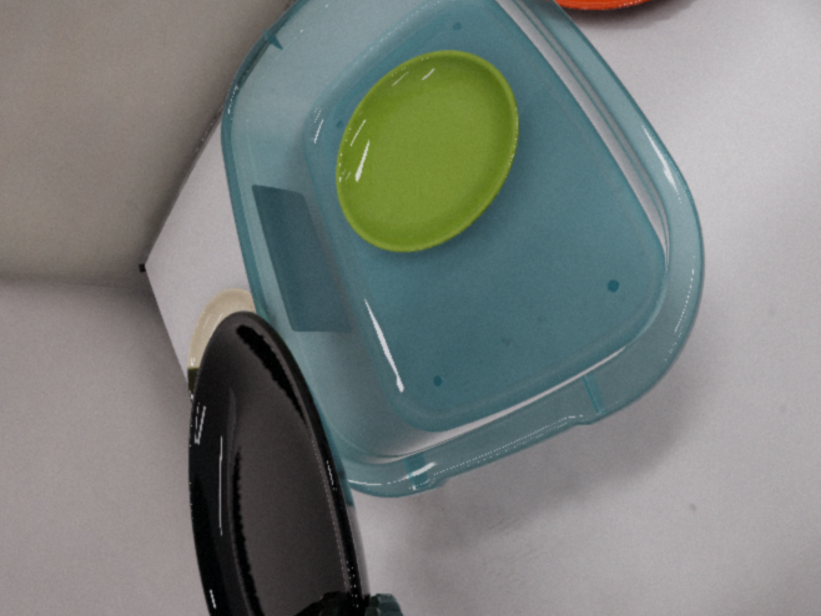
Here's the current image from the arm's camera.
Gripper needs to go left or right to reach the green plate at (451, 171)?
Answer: right
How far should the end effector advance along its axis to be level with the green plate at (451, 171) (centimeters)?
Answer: 28.2 cm
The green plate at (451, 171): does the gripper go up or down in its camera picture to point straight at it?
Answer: up
